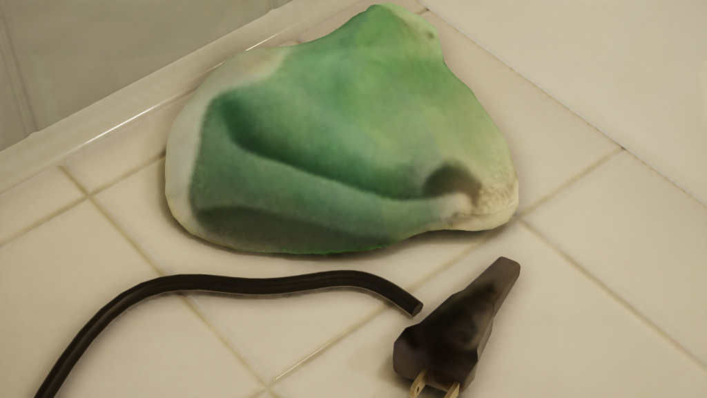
In this image, the depth of the point at (10,104) is roughly 44.1 cm.
Straight-line distance, the black power plug at (434,347) to the point at (665,161): 13.1 cm.
The black power plug at (434,347) appears at a camera distance of 38.0 cm.
The camera's distance to the point at (517,299) comes out to 41.2 cm.
The depth at the point at (609,205) is 44.0 cm.
